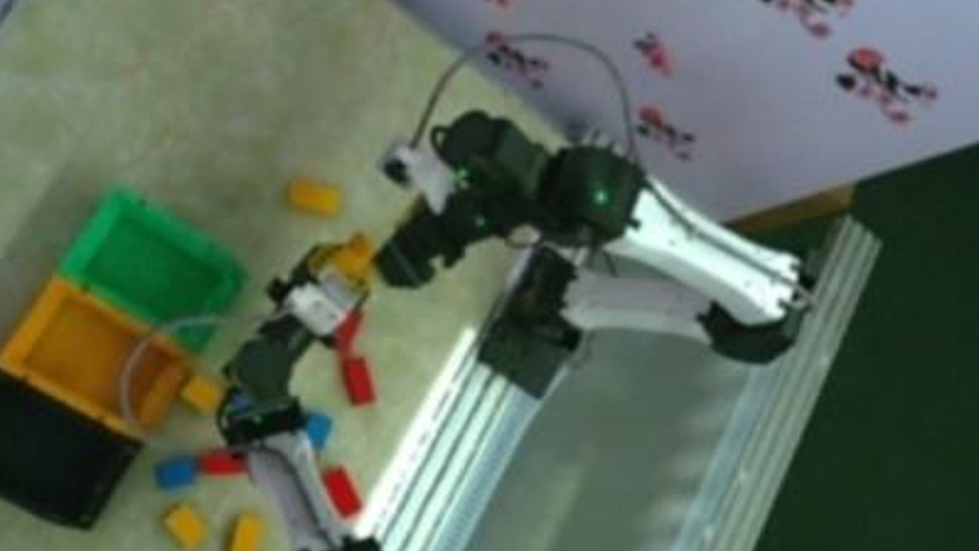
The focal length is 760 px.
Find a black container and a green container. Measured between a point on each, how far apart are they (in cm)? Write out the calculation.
Black container: pixel (52, 466), depth ≈ 90.6 cm
Green container: pixel (200, 271), depth ≈ 97.0 cm
Difference across the image ≈ 28.7 cm
Depth difference = 97.0 - 90.6 = 6.4 cm
Distance = sqrt(difference across the image^2 + depth difference^2) = sqrt(28.7^2 + 6.4^2) = 29.4 cm
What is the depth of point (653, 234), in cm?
67.1
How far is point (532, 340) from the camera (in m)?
1.10
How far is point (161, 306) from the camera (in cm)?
95.2
